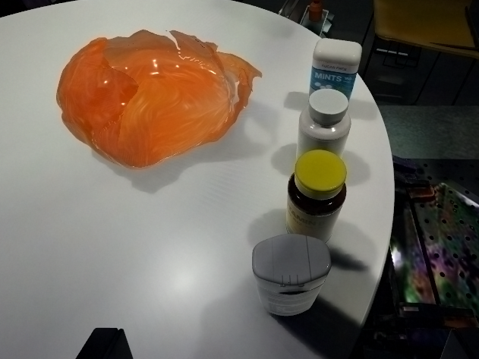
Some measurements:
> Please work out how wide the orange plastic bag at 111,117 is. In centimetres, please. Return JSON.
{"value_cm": 19.9}
